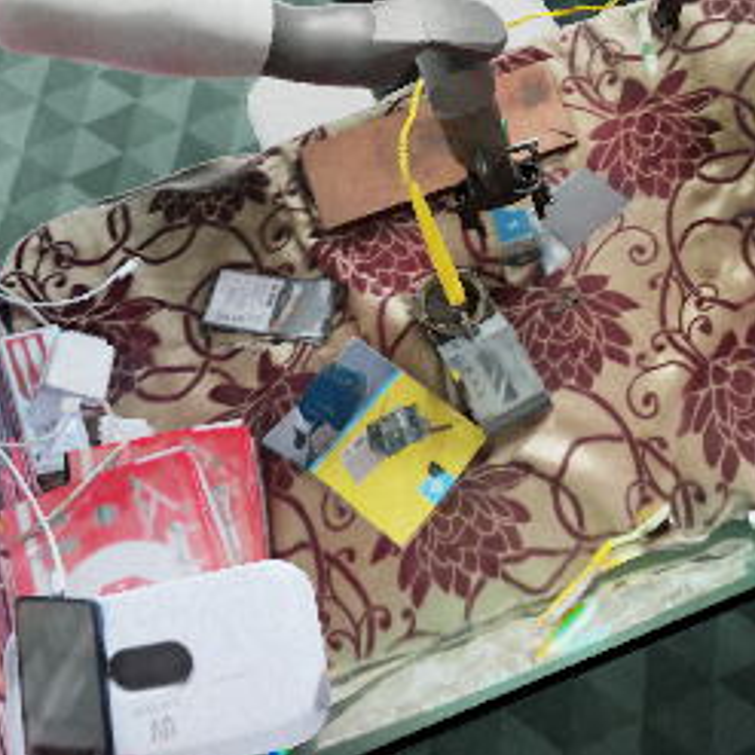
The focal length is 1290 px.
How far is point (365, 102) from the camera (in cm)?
192.0
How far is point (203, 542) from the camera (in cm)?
113.3
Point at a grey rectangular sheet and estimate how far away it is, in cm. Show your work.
Position in the image: (570, 227)
Endpoints: (540, 244), (606, 183)
Size in pixels = √((606 - 540)² + (244 - 183)²) = 90 px
Real size ≈ 9.7 cm
Depth = focal length · real size / size in pixels = 1290 · 9.7 / 90 = 139.0 cm
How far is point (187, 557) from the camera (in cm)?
112.7
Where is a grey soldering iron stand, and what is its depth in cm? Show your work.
Position in the image: (484, 368)
Endpoints: (446, 369), (513, 332)
Size in pixels = √((513 - 446)² + (369 - 332)²) = 77 px
Real size ≈ 7.1 cm
Depth = focal length · real size / size in pixels = 1290 · 7.1 / 77 = 118.9 cm
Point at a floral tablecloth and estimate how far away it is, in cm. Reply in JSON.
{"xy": [753, 301], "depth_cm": 127.3}
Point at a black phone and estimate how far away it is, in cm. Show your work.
Position in the image: (53, 704)
Endpoints: (18, 688), (109, 681)
Size in pixels = √((109 - 18)² + (688 - 681)²) = 91 px
Real size ≈ 6.8 cm
Depth = focal length · real size / size in pixels = 1290 · 6.8 / 91 = 96.4 cm
